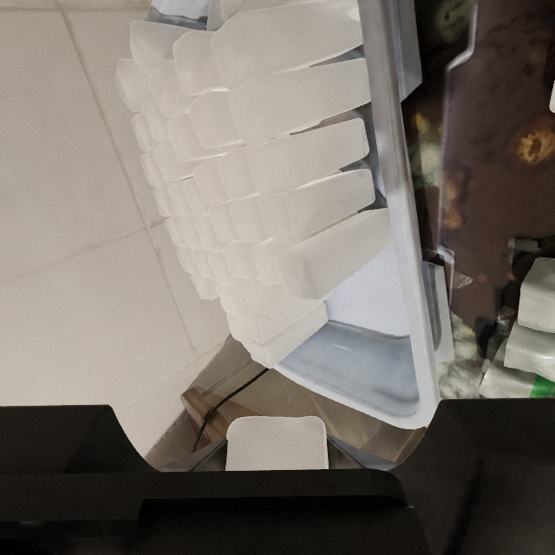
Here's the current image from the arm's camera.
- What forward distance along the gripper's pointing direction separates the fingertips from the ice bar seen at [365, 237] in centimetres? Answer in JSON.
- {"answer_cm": 18}
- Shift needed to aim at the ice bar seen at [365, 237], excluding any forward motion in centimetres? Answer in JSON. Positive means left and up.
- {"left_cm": -8, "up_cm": 4}
